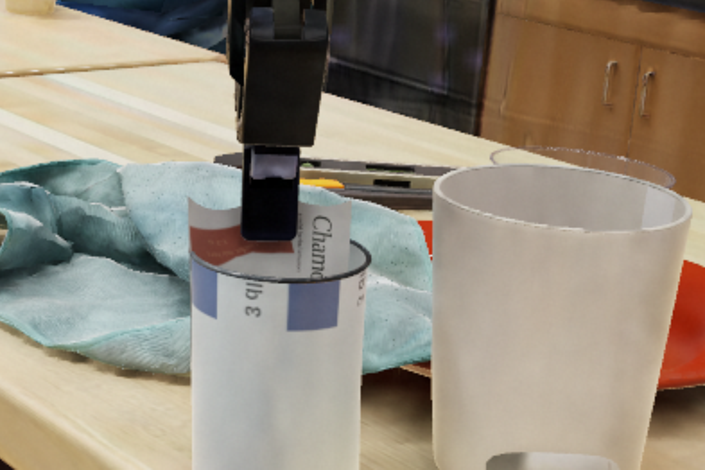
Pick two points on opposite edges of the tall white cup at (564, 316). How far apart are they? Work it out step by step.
Actual span ≈ 9.0 cm
Endpoints: (432, 316), (670, 316)
Span in pixels = 670 - 432 = 238 px
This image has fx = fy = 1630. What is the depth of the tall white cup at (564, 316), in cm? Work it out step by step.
Distance = focal length * actual span / span in pixels = 1630 * 9.0 / 238 = 61.6 cm
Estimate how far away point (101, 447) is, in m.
0.675
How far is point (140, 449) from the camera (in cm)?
67.3
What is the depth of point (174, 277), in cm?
87.7
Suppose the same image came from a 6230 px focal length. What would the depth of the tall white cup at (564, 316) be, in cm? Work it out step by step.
Distance = focal length * actual span / span in pixels = 6230 * 9.0 / 238 = 235.6 cm
